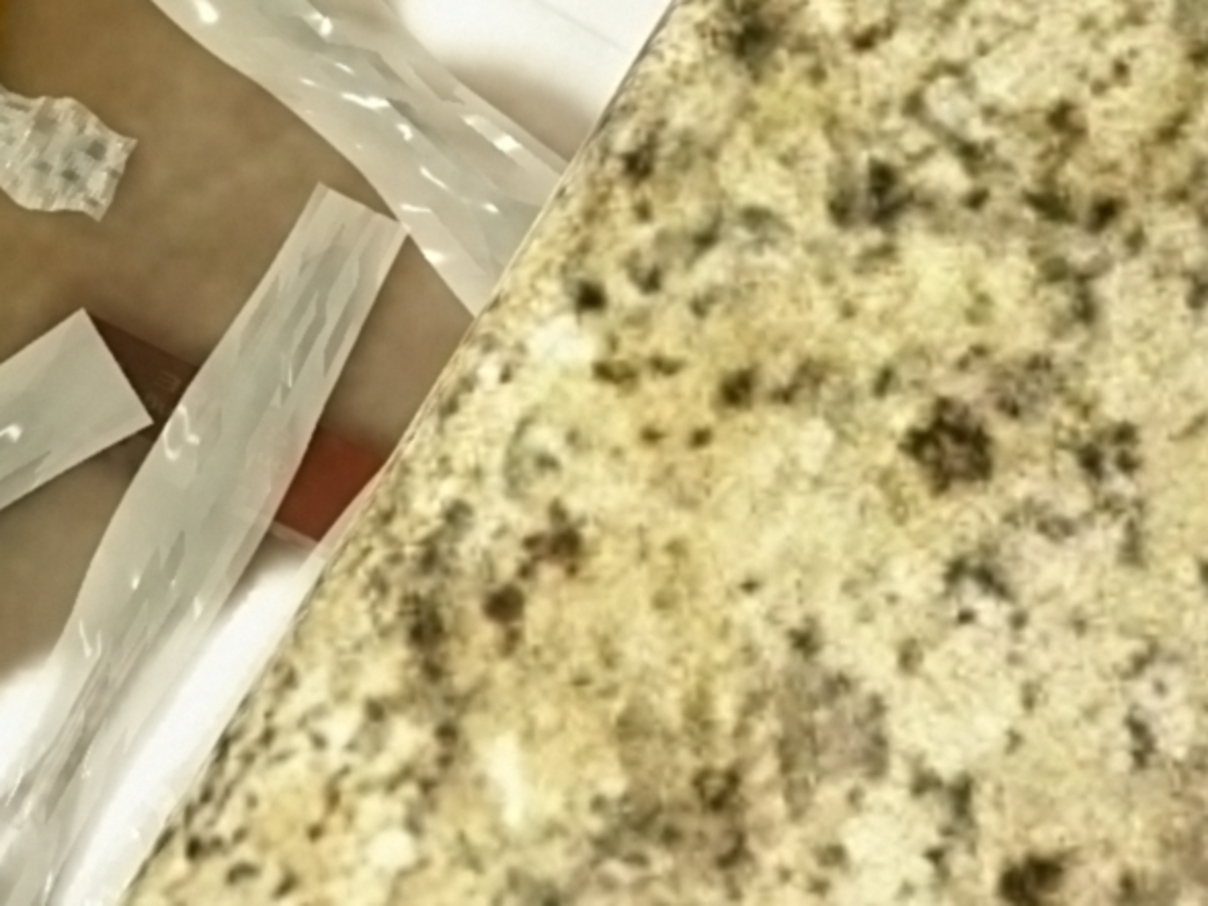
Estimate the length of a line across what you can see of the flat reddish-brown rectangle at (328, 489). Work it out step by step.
True size ≈ 2.4 cm
Edge pixels: (300, 547), (352, 443)
Size in pixels = √((352 − 300)² + (547 − 443)²) = 116 px
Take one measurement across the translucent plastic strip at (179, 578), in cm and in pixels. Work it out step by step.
True size ≈ 2.8 cm
Edge pixels: (104, 535), (223, 603)
Size in pixels = √((223 − 104)² + (603 − 535)²) = 137 px
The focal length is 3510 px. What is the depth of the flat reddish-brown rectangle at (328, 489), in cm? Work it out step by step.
Depth = focal length × true size / size in pixels = 3510 × 2.4 / 116 = 72.6 cm
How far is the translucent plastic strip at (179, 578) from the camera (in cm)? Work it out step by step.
Depth = focal length × true size / size in pixels = 3510 × 2.8 / 137 = 71.7 cm
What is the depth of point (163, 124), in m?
0.753
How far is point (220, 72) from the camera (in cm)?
75.5
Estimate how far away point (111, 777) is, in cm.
72.6
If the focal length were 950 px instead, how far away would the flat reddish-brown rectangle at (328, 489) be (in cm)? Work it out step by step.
Depth = focal length × true size / size in pixels = 950 × 2.4 / 116 = 19.7 cm
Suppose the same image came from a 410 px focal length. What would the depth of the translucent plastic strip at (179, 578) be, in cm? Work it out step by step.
Depth = focal length × true size / size in pixels = 410 × 2.8 / 137 = 8.4 cm
